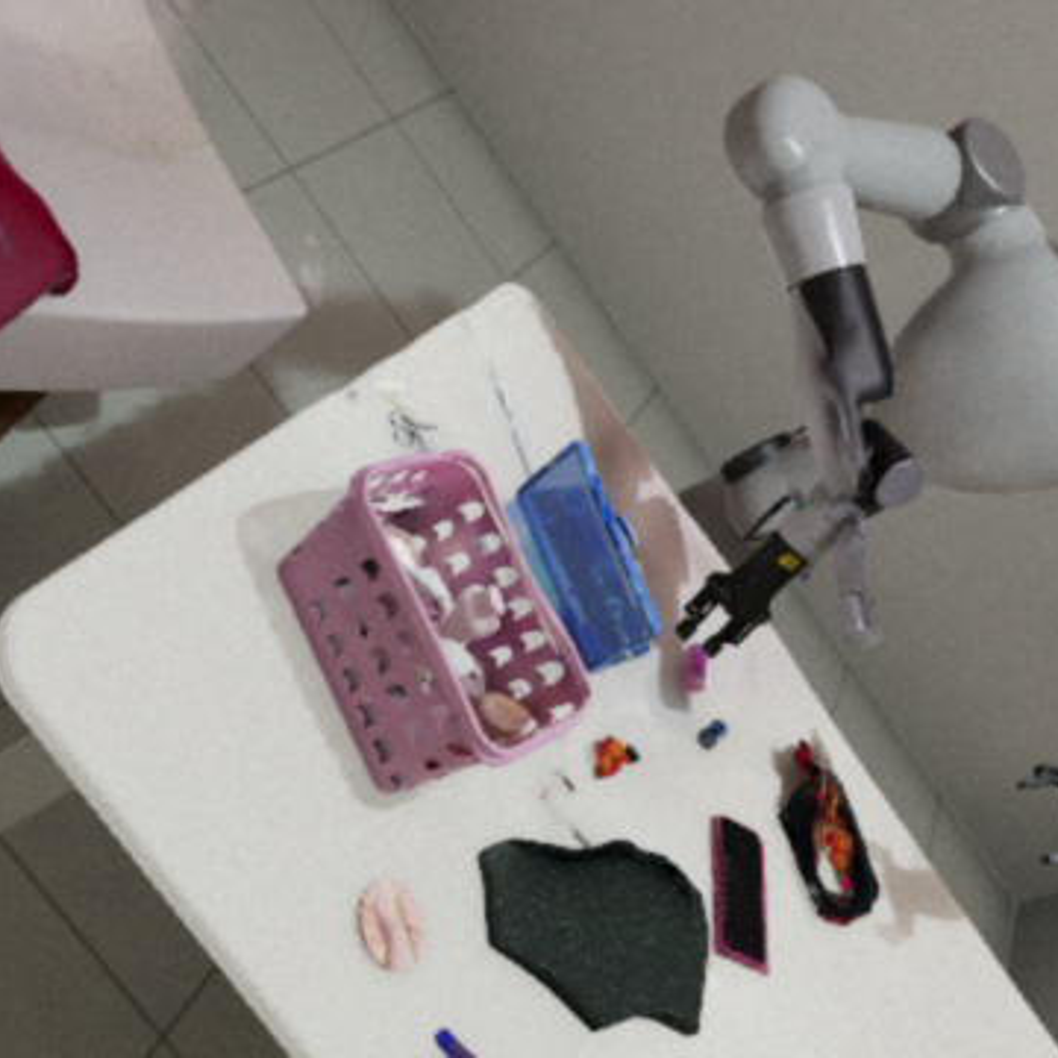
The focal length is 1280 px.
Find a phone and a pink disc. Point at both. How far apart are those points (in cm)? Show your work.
Phone: at (739, 927), depth ≈ 129.3 cm
Pink disc: at (380, 900), depth ≈ 99.3 cm
Gap across the image ≈ 35.1 cm
Depth gap = 129.3 − 99.3 = 30.0 cm
Straight-line distance = √(gap across the image² + depth gap²) = √(35.1² + 30.0²) = 46.2 cm
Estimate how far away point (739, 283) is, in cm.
313.6
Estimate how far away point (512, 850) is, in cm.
111.2
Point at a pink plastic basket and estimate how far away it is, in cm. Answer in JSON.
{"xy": [445, 495], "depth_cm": 112.9}
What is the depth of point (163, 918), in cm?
171.2
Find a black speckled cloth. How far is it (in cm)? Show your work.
Pixel: (612, 956)
Edges: (589, 1028), (593, 846)
Apparent size = √((593 − 589)² + (1028 − 846)²) = 182 px
True size ≈ 15.2 cm
Depth = focal length × true size / apparent size = 1280 × 15.2 / 182 = 106.9 cm
